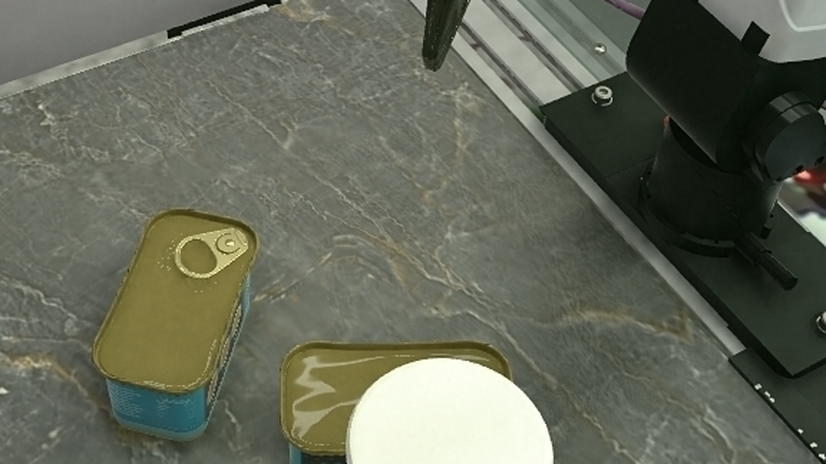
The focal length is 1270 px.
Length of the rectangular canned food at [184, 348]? Approximately 4.2 inches
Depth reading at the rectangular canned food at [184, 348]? Approximately 21.9 inches
